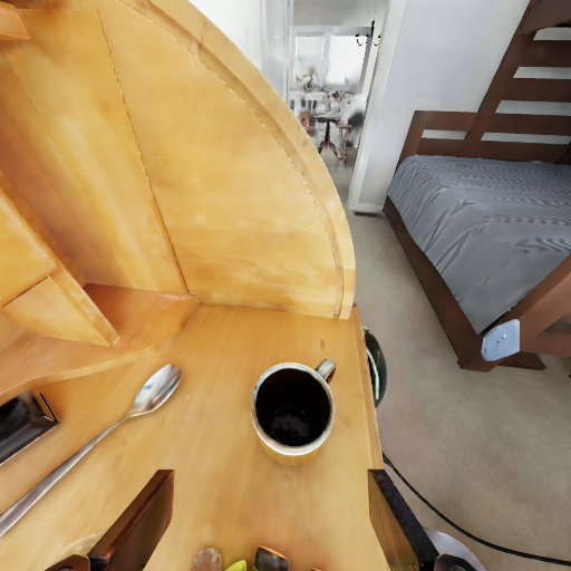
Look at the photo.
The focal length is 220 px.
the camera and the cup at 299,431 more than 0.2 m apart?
Yes.
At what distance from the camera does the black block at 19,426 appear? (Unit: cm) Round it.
Approximately 22 cm.
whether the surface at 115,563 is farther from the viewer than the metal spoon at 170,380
No.
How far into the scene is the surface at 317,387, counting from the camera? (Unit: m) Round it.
Approximately 0.22 m.
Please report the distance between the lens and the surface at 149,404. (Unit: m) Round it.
Approximately 0.26 m.
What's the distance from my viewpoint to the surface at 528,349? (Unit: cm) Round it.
Approximately 94 cm.
